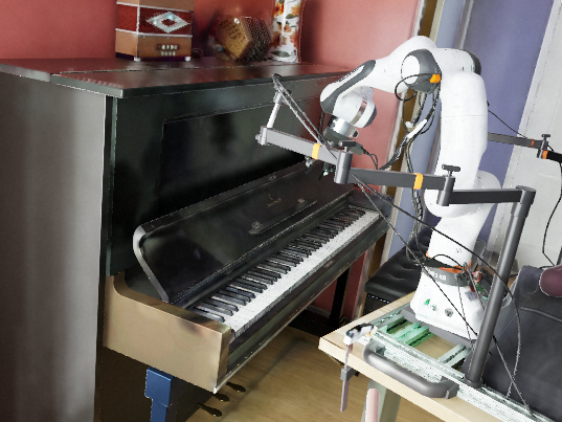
The camera is separated from pixel x=450, y=101 by 1.5 m.
In terms of distance to the camera, between the maroon pouch located at x=554, y=280 and the piano keyboard lid located at x=260, y=204 the larger belongs to the piano keyboard lid.
The distance of the white floral vase located at x=279, y=19 from the piano keyboard lid located at x=260, y=204 is about 0.9 m.
The distance from pixel x=246, y=51 to the button accordion located at x=164, y=26 is 0.4 m.
distance from the brown concertina located at x=244, y=44 to the maroon pouch located at x=554, y=280 is roughly 1.3 m
Measured from the camera, the brown concertina located at x=244, y=44 is 2.1 m away.
For the white floral vase located at x=279, y=19 versus the button accordion located at x=164, y=26, closer to the camera is the button accordion.
